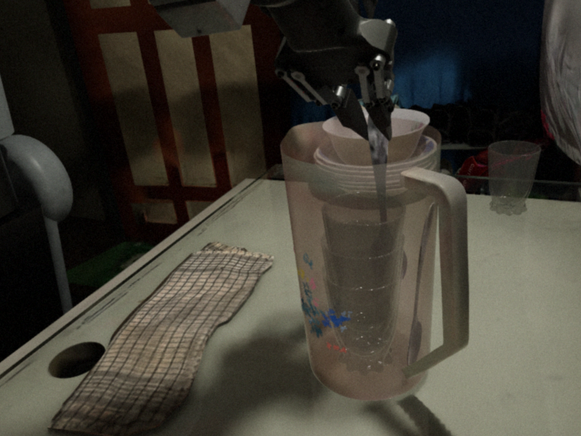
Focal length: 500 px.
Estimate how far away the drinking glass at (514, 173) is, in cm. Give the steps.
Actual size ≈ 11.7 cm
Edges: (514, 140), (514, 214)
Apparent size = 214 − 140 = 74 px
Distance from the camera = focal length × actual size / apparent size = 500 × 11.7 / 74 = 79.1 cm
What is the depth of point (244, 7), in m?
0.241
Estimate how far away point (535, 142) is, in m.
1.349
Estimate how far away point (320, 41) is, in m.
0.326
